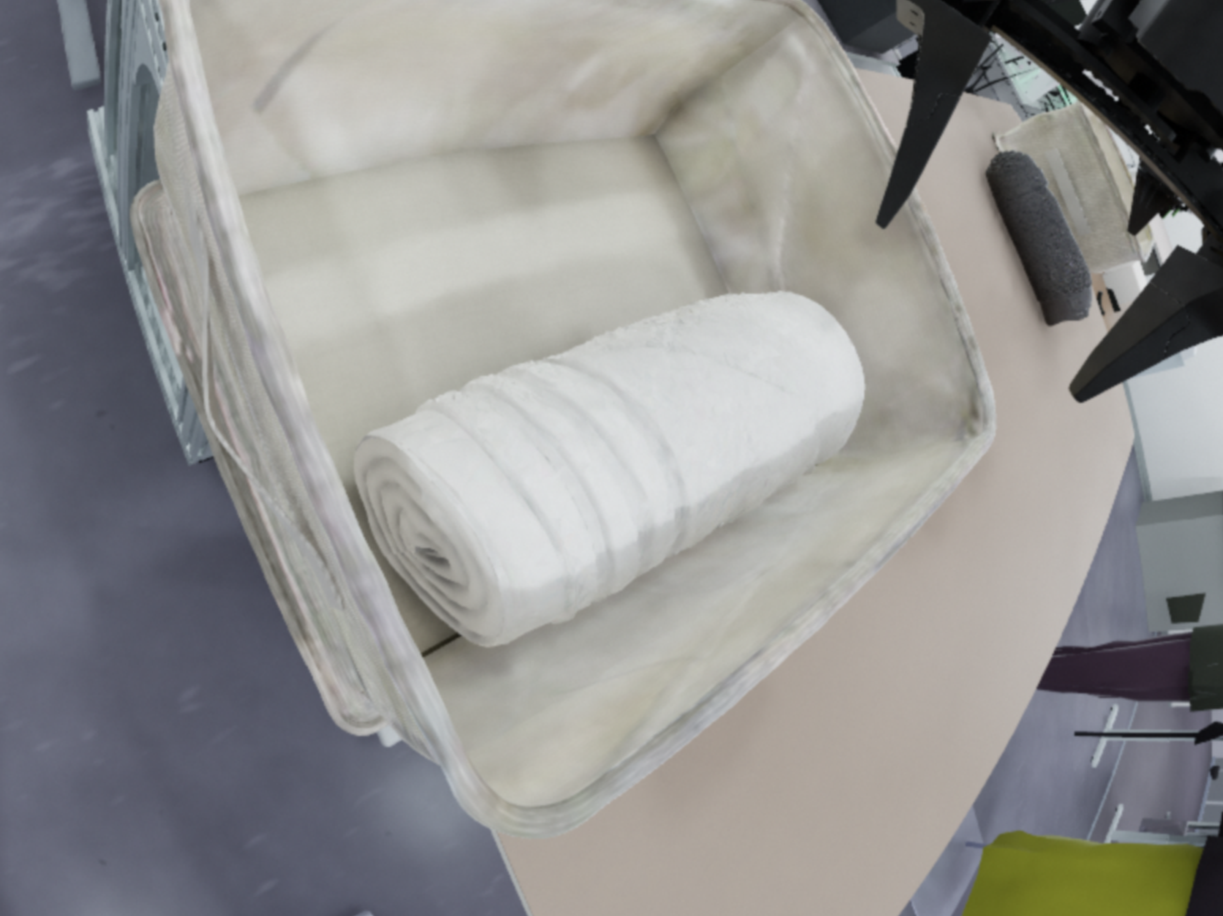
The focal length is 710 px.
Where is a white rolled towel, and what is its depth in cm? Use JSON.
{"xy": [493, 469], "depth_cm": 19.1}
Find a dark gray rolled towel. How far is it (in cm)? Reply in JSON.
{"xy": [1051, 286], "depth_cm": 63.6}
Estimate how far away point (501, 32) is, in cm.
23.4
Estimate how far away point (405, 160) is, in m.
0.27
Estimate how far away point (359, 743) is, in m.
1.10
